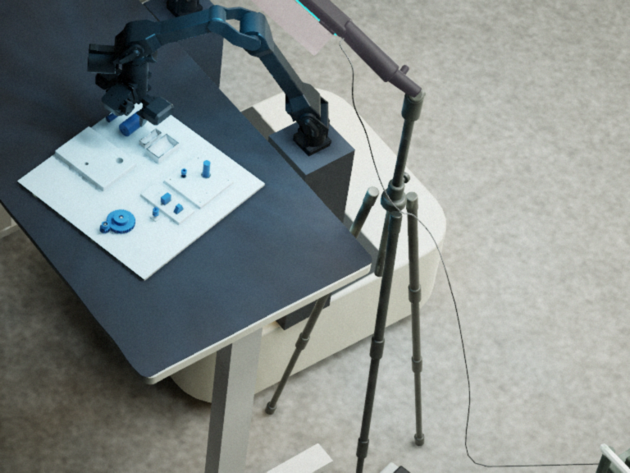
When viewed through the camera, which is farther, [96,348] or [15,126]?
[96,348]

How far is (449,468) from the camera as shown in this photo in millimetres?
5315

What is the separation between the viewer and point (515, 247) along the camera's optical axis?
579.7cm

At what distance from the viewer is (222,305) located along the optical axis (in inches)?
175.89

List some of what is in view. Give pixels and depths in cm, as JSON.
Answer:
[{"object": "light stand", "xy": [411, 104], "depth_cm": 428.6}]

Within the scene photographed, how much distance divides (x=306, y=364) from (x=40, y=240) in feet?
3.558

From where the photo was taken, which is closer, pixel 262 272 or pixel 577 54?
pixel 262 272

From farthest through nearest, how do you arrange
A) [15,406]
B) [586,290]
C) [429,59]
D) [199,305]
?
[429,59]
[586,290]
[15,406]
[199,305]

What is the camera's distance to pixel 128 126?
471.3cm

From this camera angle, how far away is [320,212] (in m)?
4.658

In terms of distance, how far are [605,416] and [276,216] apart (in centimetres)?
127.8

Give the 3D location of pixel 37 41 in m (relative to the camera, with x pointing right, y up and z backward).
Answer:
(-0.642, 0.451, -4.906)

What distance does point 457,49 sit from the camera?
6263mm

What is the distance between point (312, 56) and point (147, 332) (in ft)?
6.419

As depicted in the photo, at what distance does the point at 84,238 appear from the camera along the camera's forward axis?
179.03 inches

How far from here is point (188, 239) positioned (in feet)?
14.976

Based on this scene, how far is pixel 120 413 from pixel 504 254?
1.169 metres

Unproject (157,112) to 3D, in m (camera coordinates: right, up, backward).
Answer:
(-0.344, 0.271, -4.616)
